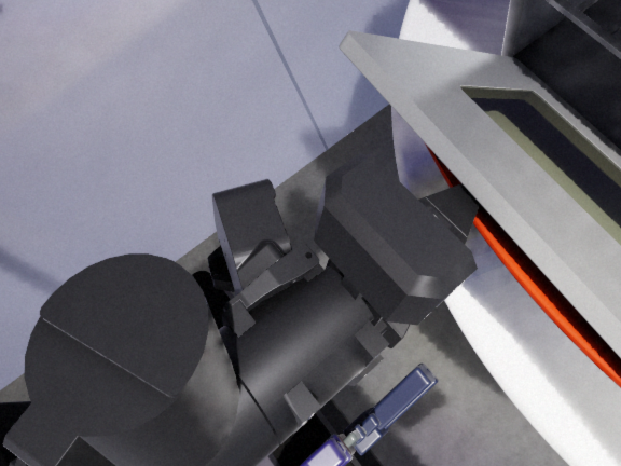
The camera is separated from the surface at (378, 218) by 196 millimeters.
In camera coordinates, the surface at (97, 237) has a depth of 1371 millimeters.
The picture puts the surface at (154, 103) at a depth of 1078 millimeters.
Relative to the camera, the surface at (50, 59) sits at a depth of 847 millimeters.
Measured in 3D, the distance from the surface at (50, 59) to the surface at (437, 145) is 797 millimeters.
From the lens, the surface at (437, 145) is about 284 millimeters away.
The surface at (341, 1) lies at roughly 1154 millimeters from the camera.
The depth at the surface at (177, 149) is 1256 millimeters.
